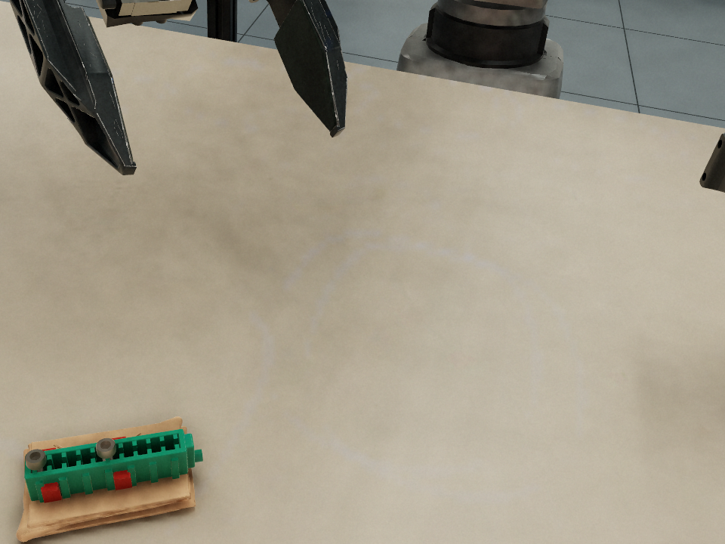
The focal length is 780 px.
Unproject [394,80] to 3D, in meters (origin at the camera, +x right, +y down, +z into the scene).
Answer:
(0.019, -0.115, 0.473)

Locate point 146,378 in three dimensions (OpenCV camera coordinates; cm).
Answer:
(-7.5, 3.7, 27.2)

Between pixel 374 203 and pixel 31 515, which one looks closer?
pixel 31 515

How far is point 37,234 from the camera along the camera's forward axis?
0.325 meters

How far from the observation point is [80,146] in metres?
0.381

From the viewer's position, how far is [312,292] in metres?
0.317

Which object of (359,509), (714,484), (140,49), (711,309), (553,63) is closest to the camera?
(359,509)

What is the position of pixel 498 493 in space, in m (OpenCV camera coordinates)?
(0.044, 0.071, 0.253)

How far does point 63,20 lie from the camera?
245mm

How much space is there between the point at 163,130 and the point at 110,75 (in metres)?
0.158

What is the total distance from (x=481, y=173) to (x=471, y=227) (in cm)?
4.9

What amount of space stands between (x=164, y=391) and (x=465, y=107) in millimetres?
264

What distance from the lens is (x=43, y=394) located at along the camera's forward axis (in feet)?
0.858

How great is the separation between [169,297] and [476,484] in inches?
5.38

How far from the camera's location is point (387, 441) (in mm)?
263

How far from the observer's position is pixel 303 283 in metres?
0.320

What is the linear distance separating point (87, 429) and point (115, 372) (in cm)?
2.6

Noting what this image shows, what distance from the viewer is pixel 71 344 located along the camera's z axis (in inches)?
11.04

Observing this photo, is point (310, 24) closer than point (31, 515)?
No

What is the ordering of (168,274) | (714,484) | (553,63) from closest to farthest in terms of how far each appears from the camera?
(714,484) < (168,274) < (553,63)

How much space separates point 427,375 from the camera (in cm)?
28.9

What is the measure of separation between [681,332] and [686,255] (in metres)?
0.056

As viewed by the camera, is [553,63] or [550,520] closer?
[550,520]
